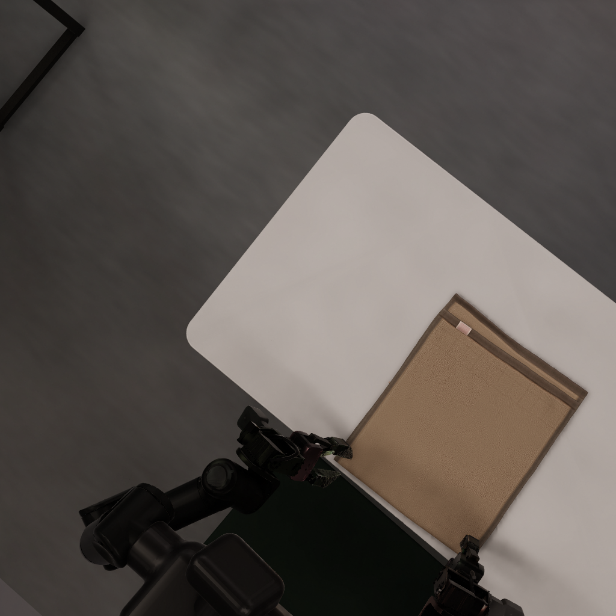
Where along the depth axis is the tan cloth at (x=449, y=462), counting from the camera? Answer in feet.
14.6 feet.
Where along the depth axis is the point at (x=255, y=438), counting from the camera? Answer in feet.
14.1 feet.
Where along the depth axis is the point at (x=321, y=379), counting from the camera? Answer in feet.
14.9 feet.
